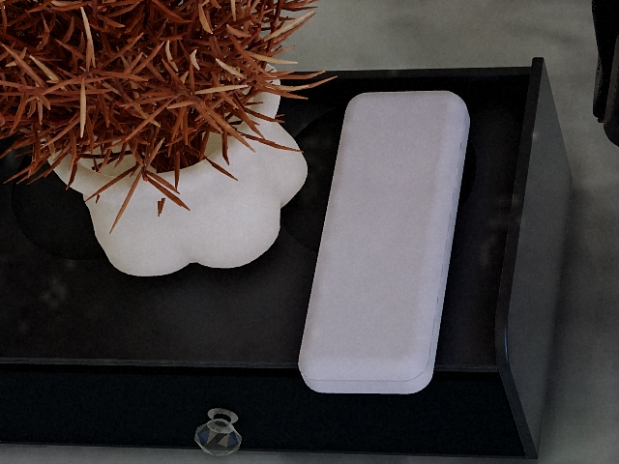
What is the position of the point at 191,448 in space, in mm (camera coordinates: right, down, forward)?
(-49, 89, 914)

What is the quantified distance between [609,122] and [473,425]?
20.5 centimetres

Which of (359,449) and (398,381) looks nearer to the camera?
(398,381)

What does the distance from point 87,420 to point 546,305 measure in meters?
0.193

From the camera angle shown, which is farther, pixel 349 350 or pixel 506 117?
pixel 506 117

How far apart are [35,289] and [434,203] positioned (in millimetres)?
168

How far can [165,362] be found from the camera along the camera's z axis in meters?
0.861

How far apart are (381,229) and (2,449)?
20.5cm

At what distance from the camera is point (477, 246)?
2.805 feet

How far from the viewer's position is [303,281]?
86.5cm

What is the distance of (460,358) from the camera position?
0.827m

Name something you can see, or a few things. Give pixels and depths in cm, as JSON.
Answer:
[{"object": "white rounded rectangular block", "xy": [389, 244], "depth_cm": 84.3}, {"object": "reddish-brown artificial plant", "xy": [156, 86], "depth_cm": 77.5}]

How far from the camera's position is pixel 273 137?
2.808 ft

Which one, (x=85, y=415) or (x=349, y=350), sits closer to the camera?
(x=349, y=350)

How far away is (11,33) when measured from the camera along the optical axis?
78.0 centimetres

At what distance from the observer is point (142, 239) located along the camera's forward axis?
852mm

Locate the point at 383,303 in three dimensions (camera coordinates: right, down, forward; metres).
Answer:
(0.028, 0.026, 0.828)

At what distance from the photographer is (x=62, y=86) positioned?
73.3cm
